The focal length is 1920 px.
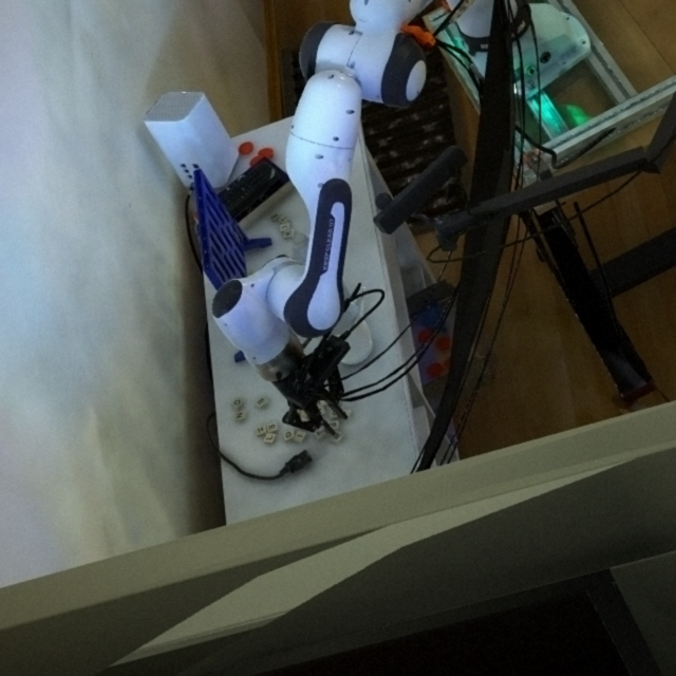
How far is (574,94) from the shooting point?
353.6 centimetres

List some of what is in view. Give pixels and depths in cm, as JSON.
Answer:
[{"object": "black power cord", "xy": [290, 466], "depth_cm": 336.0}, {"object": "white box", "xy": [169, 123], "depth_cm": 373.8}]

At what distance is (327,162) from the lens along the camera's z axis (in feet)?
10.172

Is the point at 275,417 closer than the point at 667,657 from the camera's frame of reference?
No

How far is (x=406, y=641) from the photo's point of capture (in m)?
1.406

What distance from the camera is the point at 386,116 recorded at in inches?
187.93

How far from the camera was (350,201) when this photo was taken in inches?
122.40

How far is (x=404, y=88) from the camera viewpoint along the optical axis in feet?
10.227

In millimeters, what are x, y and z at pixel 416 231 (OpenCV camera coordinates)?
(184, -248, 4492)

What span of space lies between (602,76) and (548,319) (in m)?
0.834

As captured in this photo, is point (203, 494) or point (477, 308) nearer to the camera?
point (477, 308)

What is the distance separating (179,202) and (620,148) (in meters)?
0.975

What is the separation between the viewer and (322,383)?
3206 mm

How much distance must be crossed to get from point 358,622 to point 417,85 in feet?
6.121

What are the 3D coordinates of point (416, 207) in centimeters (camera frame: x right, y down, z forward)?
(12.0, -19.8, 292.4)

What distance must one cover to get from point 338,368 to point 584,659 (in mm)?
2062

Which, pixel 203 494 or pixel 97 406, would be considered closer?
pixel 97 406

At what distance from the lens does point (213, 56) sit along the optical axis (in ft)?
14.862
